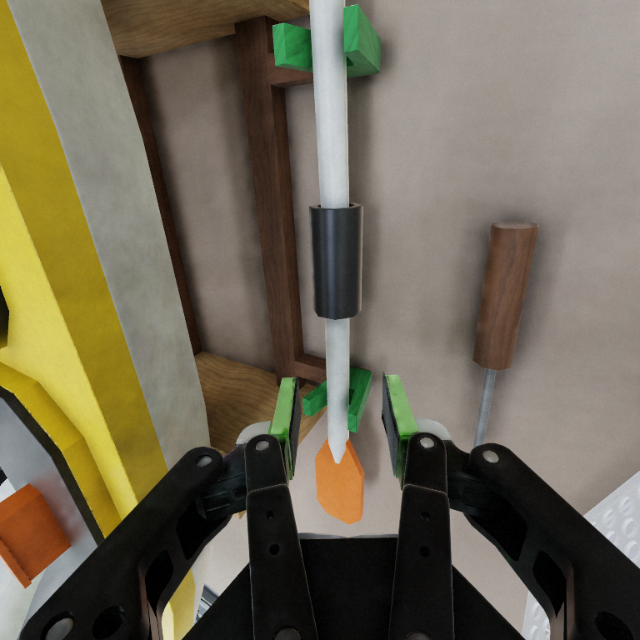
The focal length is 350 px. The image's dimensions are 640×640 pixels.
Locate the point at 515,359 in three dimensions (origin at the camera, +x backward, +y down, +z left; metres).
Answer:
(-0.175, 0.020, -0.098)

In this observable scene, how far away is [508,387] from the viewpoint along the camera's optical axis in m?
0.182

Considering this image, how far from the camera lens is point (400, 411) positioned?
0.435ft

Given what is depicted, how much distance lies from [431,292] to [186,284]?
18.9 centimetres

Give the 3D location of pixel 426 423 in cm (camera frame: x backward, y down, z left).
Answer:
(-13.2, 3.9, -4.0)

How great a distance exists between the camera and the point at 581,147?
13.1 centimetres

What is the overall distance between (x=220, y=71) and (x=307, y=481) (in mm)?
305

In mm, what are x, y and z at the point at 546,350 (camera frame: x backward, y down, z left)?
(-166, 15, -108)

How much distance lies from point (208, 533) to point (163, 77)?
24.5cm

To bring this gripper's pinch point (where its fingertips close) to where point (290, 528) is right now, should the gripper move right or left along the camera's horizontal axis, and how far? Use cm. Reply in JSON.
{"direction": "left", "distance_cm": 1.7}

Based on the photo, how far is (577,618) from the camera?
0.229 feet

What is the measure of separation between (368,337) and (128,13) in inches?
7.50

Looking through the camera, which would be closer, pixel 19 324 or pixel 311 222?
pixel 19 324

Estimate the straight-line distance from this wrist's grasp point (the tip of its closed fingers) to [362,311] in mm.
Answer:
61

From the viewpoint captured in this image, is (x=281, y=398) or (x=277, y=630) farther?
(x=281, y=398)

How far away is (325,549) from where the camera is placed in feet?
0.283

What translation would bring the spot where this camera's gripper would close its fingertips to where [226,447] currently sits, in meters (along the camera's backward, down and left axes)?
(-0.039, 0.040, 0.064)

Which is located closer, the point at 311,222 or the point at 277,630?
the point at 277,630

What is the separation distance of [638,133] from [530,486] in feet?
0.415

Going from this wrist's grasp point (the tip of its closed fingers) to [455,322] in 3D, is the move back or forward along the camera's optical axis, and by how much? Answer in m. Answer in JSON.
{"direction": "forward", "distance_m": 0.019}

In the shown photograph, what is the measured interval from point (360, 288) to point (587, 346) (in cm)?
10.5

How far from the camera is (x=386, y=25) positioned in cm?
14.5

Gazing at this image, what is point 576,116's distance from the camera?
12.8 cm

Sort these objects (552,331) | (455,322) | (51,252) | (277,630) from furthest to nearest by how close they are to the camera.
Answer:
(455,322) > (552,331) > (51,252) > (277,630)

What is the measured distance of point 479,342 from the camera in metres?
0.165

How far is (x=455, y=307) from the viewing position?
17.9 cm

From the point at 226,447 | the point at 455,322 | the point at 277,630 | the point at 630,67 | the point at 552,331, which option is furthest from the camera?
the point at 226,447
